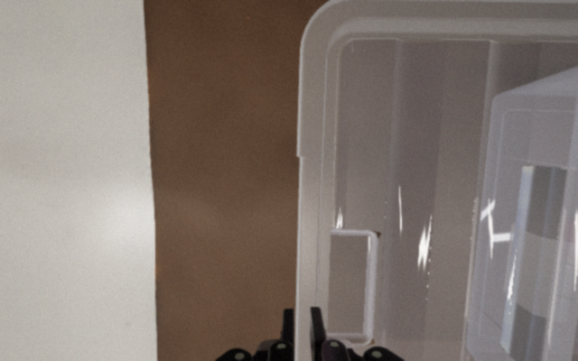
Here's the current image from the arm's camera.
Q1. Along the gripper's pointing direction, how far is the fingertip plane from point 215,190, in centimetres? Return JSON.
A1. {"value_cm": 21}

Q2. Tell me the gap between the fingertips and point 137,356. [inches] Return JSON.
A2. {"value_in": 14}

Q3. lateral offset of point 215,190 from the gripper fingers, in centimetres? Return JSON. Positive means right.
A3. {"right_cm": -10}

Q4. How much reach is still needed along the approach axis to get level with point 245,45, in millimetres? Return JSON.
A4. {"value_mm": 211}

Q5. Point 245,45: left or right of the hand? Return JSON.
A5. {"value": "left"}

